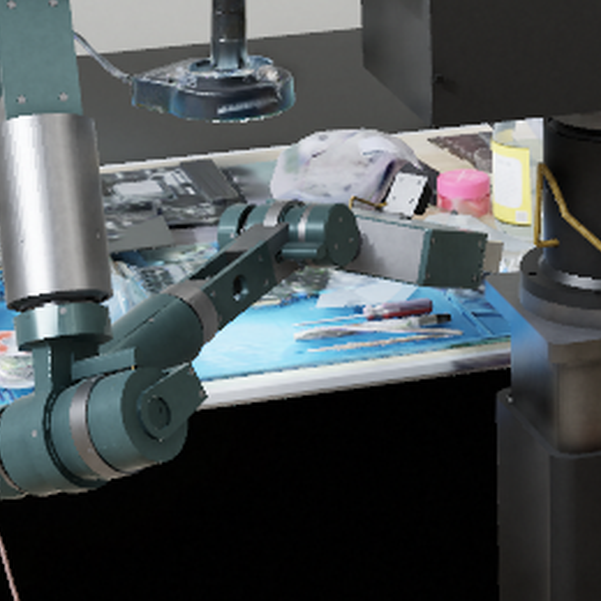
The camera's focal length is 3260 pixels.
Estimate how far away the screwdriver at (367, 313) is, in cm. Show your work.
Real span ≈ 11.4 cm
Endpoints: (294, 324), (431, 304)
Span in the image = sqrt((431 - 294)^2 + (324 - 304)^2) = 138 px
Depth = focal length * real span / span in the image = 3260 * 11.4 / 138 = 269.3 cm
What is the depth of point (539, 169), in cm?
220.1
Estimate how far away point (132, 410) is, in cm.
196.4
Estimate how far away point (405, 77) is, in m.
2.136
